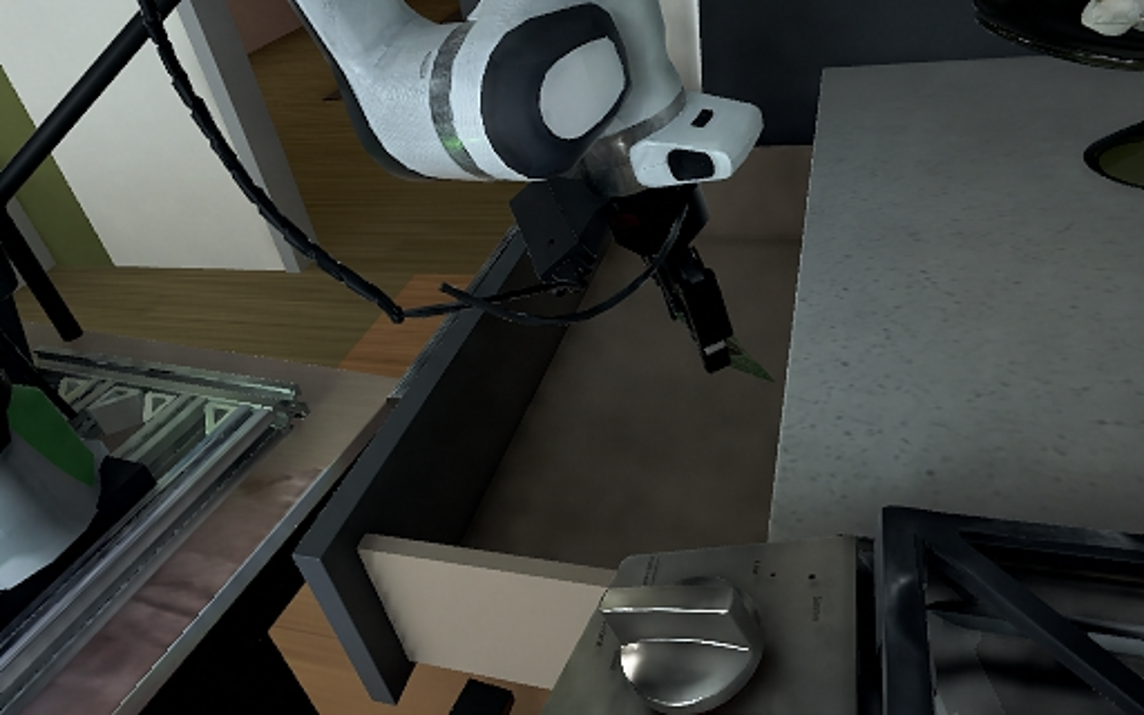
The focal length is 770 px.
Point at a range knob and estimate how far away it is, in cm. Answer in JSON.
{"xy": [716, 660], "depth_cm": 26.2}
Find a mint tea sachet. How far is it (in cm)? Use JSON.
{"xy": [738, 358], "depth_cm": 65.7}
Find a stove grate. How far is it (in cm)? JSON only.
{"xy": [899, 559], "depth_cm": 26.8}
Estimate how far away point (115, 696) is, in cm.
52.4
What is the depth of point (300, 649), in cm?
141.5
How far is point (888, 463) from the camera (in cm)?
36.4
